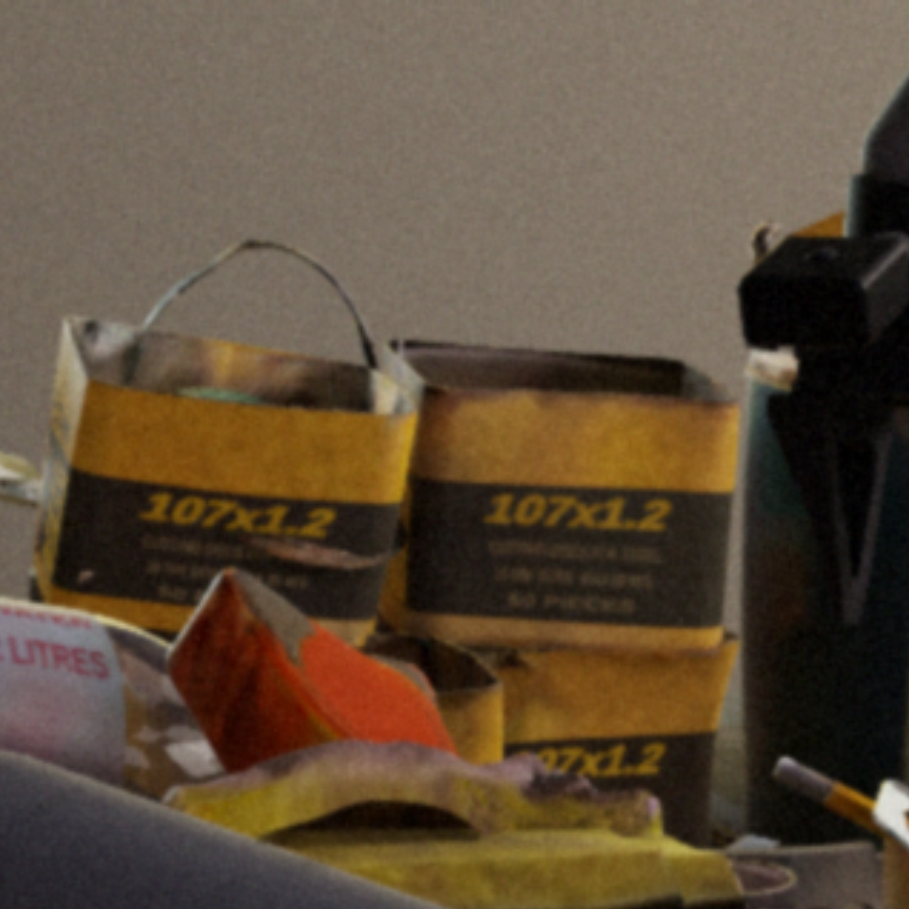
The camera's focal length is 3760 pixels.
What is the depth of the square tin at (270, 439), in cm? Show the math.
Actual span ≈ 14.4 cm
Edge pixels: (49, 422), (411, 451)
Apparent span = √((411 - 49)² + (451 - 422)²) = 363 px
Depth = focal length · actual span / apparent span = 3760 · 14.4 / 363 = 149.2 cm
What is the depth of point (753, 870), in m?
1.396
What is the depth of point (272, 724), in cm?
120.6
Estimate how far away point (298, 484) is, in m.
1.432
